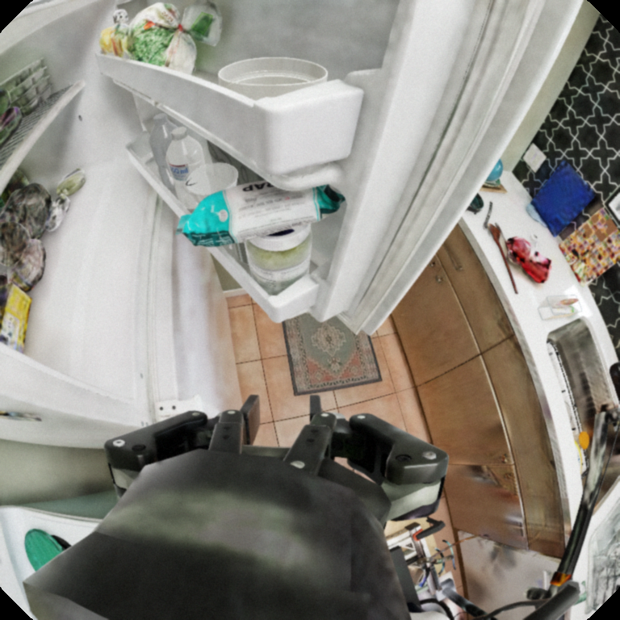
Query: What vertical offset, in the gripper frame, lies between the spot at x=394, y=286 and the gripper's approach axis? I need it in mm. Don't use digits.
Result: Up ninety-six millimetres.
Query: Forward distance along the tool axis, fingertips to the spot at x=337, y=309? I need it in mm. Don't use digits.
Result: Two hundred thirty-nine millimetres.
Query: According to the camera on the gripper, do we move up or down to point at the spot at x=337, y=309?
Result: Up.
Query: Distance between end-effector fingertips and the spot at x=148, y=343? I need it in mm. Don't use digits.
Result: Four hundred six millimetres.
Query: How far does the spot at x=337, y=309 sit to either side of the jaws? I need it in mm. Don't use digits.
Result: Right fifty-eight millimetres.
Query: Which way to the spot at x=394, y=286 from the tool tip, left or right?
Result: Right.
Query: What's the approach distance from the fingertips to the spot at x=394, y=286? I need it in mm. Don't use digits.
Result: One hundred sixty-seven millimetres.
